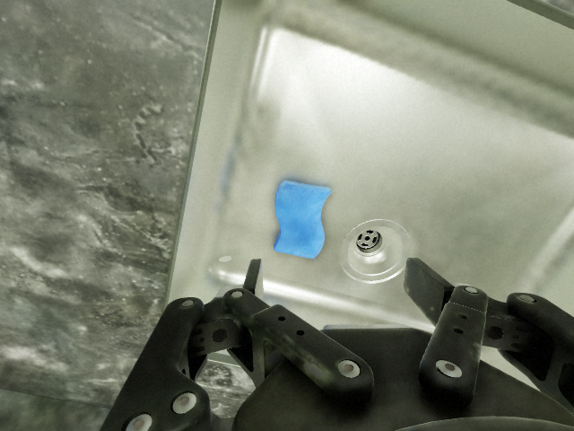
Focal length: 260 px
> How far back from the lens is the blue sponge @ (x=309, y=241)?
Options: 38.7 cm | 62.6 cm
38.7 cm
> 20 cm — is the surface at (x=230, y=241) closer than that to the camera?
Options: Yes | No
No
> I need to know which is nearer the camera, the surface at (x=329, y=181) or the surface at (x=92, y=246).
Options: the surface at (x=92, y=246) | the surface at (x=329, y=181)
the surface at (x=92, y=246)
